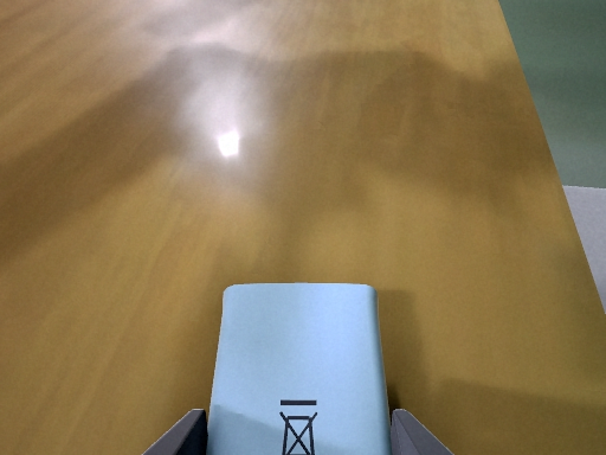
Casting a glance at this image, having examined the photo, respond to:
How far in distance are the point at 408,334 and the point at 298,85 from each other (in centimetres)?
15.9

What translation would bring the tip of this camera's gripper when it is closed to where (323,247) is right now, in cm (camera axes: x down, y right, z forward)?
(-3.8, 0.9, 6.3)

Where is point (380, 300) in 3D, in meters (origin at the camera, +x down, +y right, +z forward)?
(0.026, 0.028, 0.127)

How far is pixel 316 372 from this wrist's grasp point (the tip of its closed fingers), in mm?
13

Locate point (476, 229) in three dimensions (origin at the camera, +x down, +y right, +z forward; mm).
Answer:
(1, 73, 147)

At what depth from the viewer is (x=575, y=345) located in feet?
0.386

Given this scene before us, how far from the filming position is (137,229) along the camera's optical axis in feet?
0.478

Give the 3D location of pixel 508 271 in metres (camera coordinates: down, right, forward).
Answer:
(0.017, 0.079, 0.135)

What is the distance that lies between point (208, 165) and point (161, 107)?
0.059 metres

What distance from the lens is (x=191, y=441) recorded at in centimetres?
6.6

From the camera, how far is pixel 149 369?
0.112 m

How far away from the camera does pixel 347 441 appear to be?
0.074 meters

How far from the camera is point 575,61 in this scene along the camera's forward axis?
1140mm

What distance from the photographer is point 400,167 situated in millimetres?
170

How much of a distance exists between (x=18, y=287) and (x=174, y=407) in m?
0.077

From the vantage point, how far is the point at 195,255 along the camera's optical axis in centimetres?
13.8

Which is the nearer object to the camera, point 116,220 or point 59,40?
point 116,220

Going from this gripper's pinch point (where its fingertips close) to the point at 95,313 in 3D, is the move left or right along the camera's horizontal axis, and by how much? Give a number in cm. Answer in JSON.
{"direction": "left", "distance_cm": 7.2}

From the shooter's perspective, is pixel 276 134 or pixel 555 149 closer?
pixel 276 134

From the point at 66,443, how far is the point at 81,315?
4.0 centimetres

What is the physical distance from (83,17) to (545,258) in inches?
13.48

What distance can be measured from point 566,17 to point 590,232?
134.8 centimetres

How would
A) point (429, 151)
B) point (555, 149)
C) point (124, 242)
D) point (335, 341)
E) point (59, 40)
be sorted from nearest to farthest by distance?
point (335, 341), point (124, 242), point (429, 151), point (59, 40), point (555, 149)

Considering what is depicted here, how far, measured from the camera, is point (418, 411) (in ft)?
0.345

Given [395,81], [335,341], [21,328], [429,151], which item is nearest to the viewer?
[335,341]

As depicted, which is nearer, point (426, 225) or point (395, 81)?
point (426, 225)
